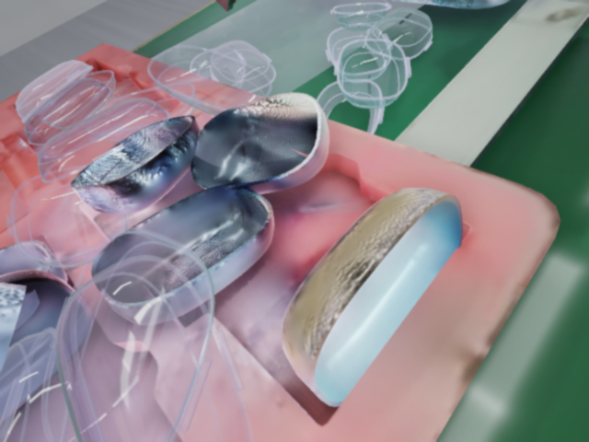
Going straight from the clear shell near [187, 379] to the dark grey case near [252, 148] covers 11.5 cm.
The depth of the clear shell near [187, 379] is 7.1 cm.
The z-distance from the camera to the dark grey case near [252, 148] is 16.4 cm.
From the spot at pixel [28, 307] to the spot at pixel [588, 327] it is 19.8 cm.
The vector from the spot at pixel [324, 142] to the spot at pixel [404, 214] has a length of 5.7 cm.
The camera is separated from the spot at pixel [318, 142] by 12.5 cm.
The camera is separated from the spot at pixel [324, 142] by 13.0 cm.
